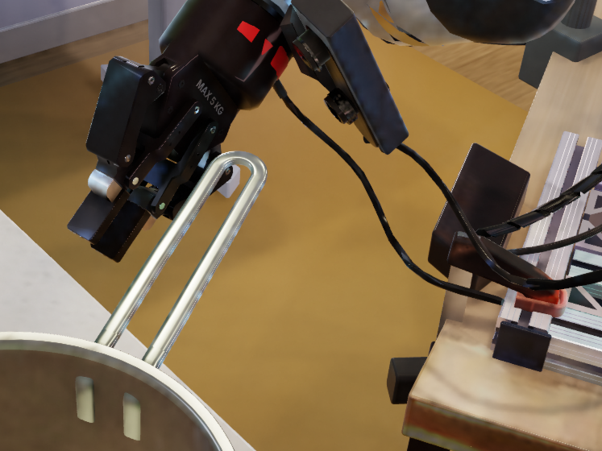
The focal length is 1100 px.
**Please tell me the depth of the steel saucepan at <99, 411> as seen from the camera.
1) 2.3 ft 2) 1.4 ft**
2

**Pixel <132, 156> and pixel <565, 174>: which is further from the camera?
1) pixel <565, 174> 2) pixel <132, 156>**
1

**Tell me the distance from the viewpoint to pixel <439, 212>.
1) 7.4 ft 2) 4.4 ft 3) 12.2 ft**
1

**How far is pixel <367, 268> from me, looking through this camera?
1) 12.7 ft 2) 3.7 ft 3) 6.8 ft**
3

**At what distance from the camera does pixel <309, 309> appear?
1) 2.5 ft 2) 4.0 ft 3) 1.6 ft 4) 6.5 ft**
4

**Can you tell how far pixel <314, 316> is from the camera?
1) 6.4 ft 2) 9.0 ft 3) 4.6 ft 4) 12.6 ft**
1

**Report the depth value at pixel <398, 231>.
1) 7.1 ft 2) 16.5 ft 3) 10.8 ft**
1

